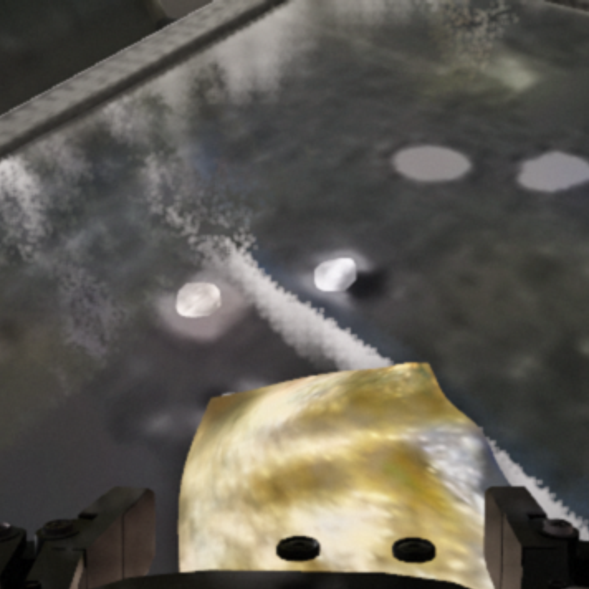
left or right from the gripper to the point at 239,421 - left
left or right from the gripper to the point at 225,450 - left
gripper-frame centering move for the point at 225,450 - 5.2 cm to the left / 2.5 cm down
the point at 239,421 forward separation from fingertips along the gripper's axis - 16.4 cm
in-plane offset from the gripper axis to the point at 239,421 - 4.8 cm to the left / 1.4 cm down
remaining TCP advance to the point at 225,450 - 15.5 cm
